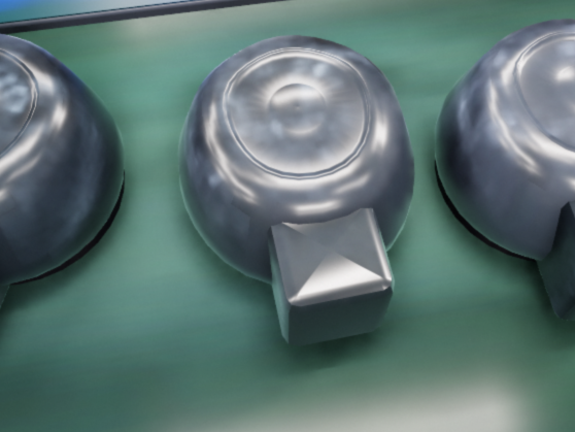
<question>Could you tell me how far apart the surface at (150, 328) and the surface at (464, 359) really are? Report lengths in m. Tell me briefly.</question>
<answer>0.101 m</answer>
<question>What is the depth value of the surface at (448, 271)? Report lengths in m. Tell me briefly.</question>
<answer>Roughly 0.244 m from the viewpoint.</answer>
<question>Work out how far the surface at (62, 364) is from the camera's viewpoint. Report lengths in m. Tell me briefly.</question>
<answer>Estimated at 0.230 m.</answer>
<question>Find the depth of the surface at (464, 359). Report lengths in m. Tell me briefly.</question>
<answer>0.230 m or so.</answer>
<question>Is the surface at (455, 233) nearer than 0.14 m to the camera or not? Return a boolean.</question>
<answer>false</answer>
<question>I'd like to know the distance between the surface at (169, 427) and the surface at (414, 416). Report lengths in m. Tell me briefly.</question>
<answer>It comes to 0.075 m.</answer>
<question>Give me the direct distance from the surface at (448, 271) to the surface at (62, 364). Report lengths in m. Tell me briefly.</question>
<answer>My estimate is 0.129 m.</answer>
<question>Is the surface at (150, 328) out past 0.11 m from the camera? Return a boolean.</question>
<answer>true</answer>
